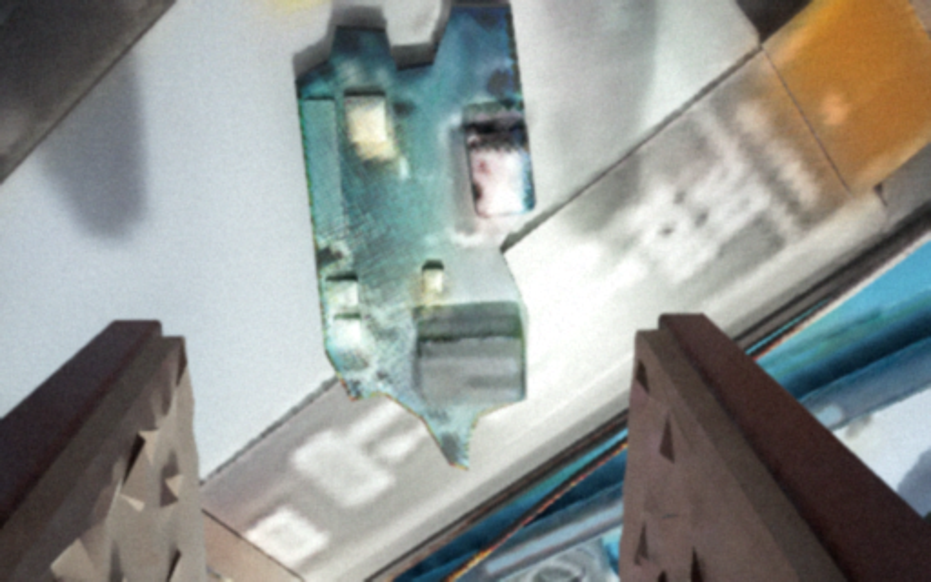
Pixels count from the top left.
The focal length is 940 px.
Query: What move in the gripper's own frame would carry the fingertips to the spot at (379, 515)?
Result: left 0.2 inches, down 0.8 inches, forward 1.1 inches
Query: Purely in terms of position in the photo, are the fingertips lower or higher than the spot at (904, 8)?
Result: lower
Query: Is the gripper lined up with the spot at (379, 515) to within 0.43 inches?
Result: no
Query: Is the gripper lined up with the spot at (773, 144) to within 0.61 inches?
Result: no
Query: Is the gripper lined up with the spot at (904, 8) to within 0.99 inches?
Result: no
